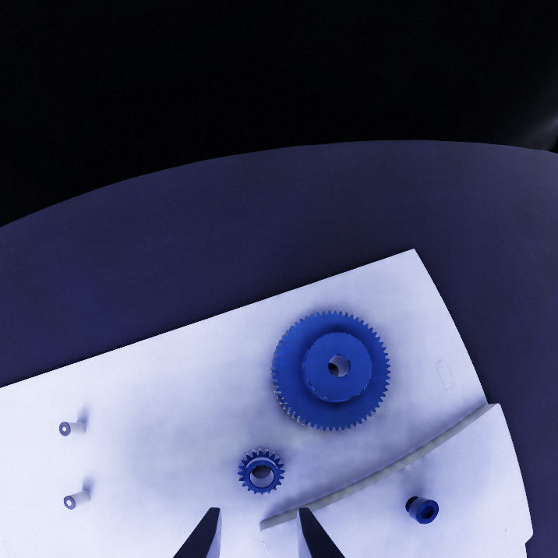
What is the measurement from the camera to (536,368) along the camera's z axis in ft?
0.56

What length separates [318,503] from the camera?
0.399ft

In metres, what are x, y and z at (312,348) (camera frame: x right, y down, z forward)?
(0.016, 0.032, 0.141)

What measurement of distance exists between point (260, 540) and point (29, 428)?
14.8 centimetres

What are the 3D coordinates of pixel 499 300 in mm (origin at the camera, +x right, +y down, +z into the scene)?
(165, 13, 191)

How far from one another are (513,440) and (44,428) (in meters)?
0.30

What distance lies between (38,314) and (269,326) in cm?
15.6

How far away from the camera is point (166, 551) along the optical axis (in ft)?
0.35

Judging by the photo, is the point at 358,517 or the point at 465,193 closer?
the point at 358,517

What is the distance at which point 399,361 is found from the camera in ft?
0.53

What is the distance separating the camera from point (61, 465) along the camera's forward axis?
0.394 ft

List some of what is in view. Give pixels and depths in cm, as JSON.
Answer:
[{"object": "blue bolt", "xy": [425, 508], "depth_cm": 10.7}, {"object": "small blue gear", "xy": [268, 457], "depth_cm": 12.7}]

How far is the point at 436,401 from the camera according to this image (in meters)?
0.15

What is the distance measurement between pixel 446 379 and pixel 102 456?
0.20 meters

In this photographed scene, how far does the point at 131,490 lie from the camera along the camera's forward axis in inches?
4.75

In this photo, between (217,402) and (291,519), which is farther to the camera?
(217,402)

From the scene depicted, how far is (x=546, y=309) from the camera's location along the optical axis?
19.2 centimetres

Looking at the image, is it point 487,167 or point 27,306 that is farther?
point 487,167
